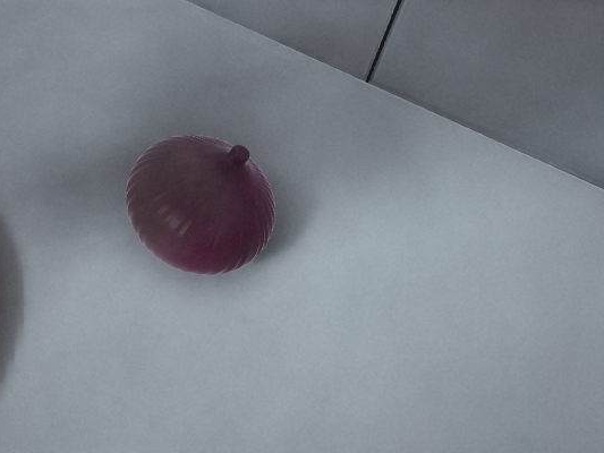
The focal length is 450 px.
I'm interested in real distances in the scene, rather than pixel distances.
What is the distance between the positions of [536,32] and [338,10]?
0.396 ft

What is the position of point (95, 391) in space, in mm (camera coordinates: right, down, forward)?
(-100, 80, 219)

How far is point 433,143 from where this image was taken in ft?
1.04

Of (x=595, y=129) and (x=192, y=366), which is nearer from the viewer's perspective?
(x=192, y=366)

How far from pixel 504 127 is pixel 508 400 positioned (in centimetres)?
18.7

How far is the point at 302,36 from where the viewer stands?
0.33m

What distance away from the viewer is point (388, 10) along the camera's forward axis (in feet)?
0.92

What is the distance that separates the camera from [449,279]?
0.28m

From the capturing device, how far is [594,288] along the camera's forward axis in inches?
11.41

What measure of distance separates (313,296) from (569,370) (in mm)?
157

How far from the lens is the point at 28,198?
9.98 inches

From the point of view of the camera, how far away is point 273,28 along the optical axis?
329 mm

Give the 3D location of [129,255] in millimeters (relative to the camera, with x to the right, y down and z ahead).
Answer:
(-95, 16, 250)

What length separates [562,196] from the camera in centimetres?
31.7

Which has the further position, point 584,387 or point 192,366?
point 584,387

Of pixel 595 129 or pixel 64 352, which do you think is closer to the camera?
pixel 64 352

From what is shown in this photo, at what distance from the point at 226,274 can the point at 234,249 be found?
4.7 centimetres

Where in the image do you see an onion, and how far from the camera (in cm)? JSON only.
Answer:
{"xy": [198, 181], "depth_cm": 20.3}
